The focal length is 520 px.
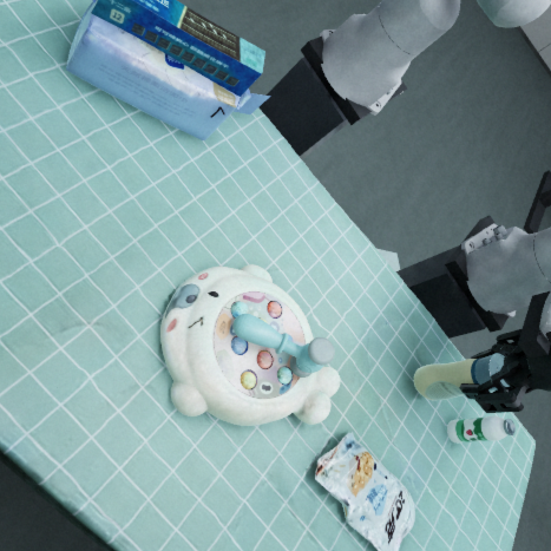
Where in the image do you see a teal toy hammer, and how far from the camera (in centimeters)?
(303,367), 64.8 centimeters

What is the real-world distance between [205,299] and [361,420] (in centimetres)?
31.6

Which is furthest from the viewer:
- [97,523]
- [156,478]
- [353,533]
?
[353,533]

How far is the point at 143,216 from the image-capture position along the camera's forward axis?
0.686 meters

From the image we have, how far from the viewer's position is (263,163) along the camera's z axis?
0.831 m

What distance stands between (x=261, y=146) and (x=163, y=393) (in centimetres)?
41.9

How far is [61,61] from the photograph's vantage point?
2.254 ft

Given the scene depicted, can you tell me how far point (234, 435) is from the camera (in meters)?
0.665

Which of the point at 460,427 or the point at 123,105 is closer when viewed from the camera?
the point at 123,105

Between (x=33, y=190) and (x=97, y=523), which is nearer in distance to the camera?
(x=97, y=523)

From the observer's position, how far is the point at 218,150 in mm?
788

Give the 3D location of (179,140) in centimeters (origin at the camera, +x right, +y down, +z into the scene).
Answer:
(-13.7, -19.4, 75.3)

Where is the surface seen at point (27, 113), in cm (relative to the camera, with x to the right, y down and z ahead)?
(-29.9, -19.6, 64.1)

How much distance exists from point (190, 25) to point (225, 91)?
0.310 feet

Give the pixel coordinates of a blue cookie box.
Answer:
(237,59)

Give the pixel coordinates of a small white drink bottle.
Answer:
(496, 432)

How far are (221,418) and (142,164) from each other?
0.350 metres

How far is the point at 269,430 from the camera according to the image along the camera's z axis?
694 millimetres

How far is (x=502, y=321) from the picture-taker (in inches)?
40.44

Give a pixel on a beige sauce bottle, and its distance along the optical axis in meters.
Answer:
(438, 387), 0.793 meters

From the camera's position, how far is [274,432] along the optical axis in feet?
2.286
